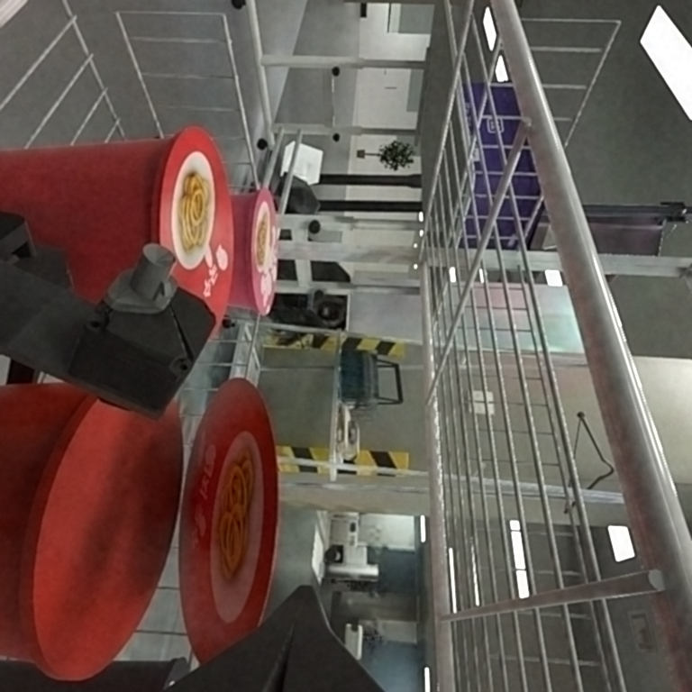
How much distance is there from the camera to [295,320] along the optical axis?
203.2 cm

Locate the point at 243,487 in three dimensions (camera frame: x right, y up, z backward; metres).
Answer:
(-0.038, -0.052, -0.166)

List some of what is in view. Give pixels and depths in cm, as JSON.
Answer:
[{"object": "teal basket", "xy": [353, 365], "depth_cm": 174.0}, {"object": "white wire rack", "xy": [660, 530], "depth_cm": 9.3}]

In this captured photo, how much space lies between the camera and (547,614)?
1.004 feet

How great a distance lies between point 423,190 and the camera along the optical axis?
1.810 meters

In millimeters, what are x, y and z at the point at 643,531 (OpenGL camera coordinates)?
(63, -39, -95)

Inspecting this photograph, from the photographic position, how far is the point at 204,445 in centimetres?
21.2

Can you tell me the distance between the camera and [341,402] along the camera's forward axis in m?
1.710

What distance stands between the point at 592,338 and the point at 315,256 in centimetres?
38.6

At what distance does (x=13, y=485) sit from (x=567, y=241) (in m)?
0.180

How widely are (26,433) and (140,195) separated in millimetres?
105

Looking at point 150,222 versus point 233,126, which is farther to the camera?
point 233,126

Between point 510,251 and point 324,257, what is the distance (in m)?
0.196

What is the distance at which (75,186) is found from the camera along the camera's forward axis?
196 millimetres

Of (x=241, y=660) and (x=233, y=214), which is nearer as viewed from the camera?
(x=241, y=660)

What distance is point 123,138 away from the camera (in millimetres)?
377

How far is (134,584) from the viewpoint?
0.594ft

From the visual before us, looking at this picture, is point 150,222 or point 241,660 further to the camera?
point 150,222
